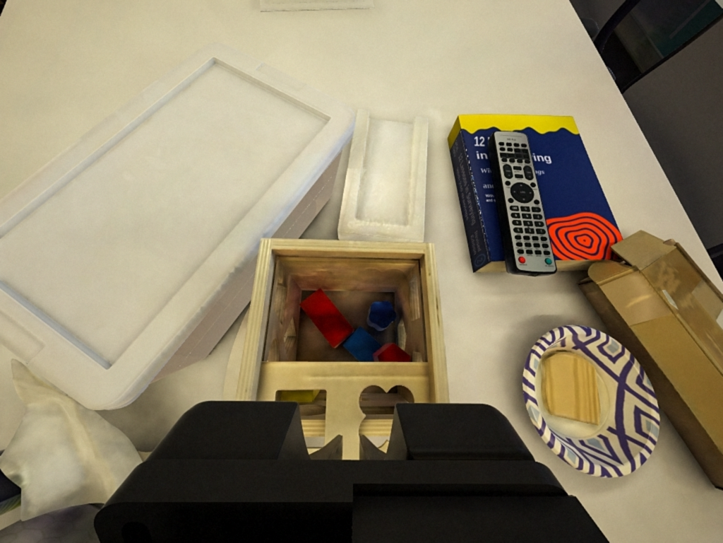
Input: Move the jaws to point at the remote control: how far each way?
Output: right: 20.4 centimetres, up: 13.2 centimetres
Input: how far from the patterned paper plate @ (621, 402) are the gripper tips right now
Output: 35.1 centimetres
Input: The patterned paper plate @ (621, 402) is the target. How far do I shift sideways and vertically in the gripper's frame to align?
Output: right: 31.2 centimetres, down: 9.9 centimetres
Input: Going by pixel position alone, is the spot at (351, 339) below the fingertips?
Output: no
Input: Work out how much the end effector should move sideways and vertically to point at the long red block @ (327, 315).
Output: left: 3.0 centimetres, up: 0.5 centimetres
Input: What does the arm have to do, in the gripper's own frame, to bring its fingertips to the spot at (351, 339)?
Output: left: 0.3 centimetres, down: 1.8 centimetres, forward: 13.5 centimetres
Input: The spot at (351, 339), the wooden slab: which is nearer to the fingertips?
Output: the spot at (351, 339)
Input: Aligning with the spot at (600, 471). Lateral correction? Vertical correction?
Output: right: 24.5 centimetres, down: 13.1 centimetres
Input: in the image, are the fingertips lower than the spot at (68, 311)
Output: yes
